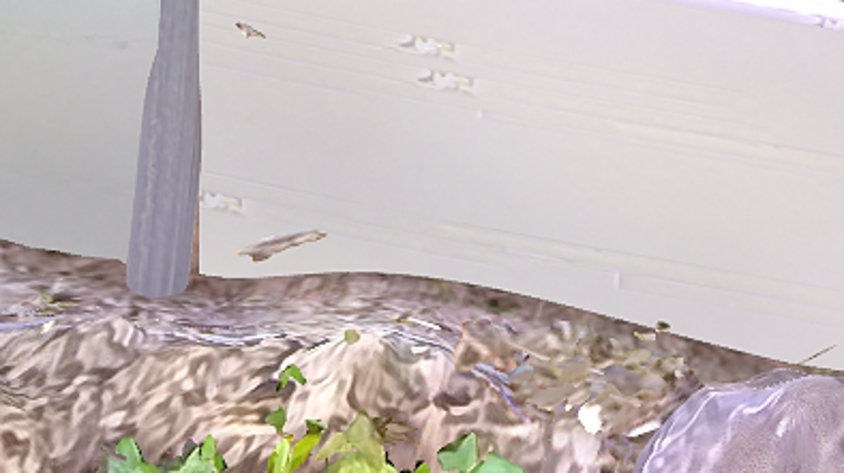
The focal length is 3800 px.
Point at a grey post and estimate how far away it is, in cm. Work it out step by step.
Pixel: (172, 90)
Endpoints: (139, 145), (200, 151)
Size in pixels = √((200 - 139)² + (151 - 145)²) = 61 px
Real size ≈ 2.9 cm
Distance from the camera = focal length × real size / size in pixels = 3800 × 2.9 / 61 = 180.7 cm
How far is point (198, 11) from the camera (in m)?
1.782
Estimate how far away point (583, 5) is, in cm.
172.4
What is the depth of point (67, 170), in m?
1.849
